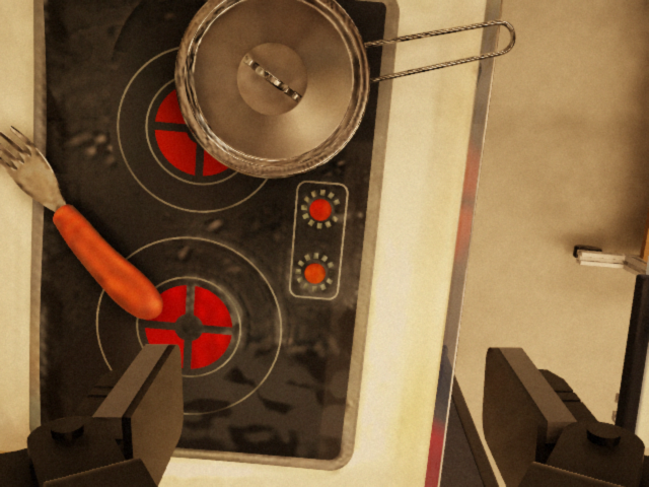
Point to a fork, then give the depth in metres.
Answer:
[125, 286], 0.376 metres

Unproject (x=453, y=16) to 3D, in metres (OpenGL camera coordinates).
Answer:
(0.070, 0.122, -0.366)

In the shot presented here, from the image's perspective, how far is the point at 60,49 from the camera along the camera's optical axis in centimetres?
36.6

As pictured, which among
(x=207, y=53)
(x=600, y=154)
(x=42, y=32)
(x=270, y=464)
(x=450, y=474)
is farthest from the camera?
(x=600, y=154)

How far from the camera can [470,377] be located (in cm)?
112.7

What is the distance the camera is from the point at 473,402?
113.5 cm

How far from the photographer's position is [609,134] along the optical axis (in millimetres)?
1049

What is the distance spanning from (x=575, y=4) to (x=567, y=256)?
1.260 feet

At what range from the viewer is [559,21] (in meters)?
1.017

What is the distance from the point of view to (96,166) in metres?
0.378

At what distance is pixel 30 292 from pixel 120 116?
116 millimetres

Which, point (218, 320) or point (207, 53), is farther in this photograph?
point (218, 320)

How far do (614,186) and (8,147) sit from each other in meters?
0.932

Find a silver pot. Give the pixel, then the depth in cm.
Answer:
(479, 24), 33.2 cm

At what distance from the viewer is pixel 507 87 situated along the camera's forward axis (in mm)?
1036

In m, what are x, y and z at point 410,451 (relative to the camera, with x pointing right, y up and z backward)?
(0.052, -0.128, -0.415)

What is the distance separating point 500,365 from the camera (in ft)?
0.455

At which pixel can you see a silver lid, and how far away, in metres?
(290, 76), 0.338 metres

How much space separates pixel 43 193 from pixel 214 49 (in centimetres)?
12.9

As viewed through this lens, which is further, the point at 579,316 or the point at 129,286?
the point at 579,316
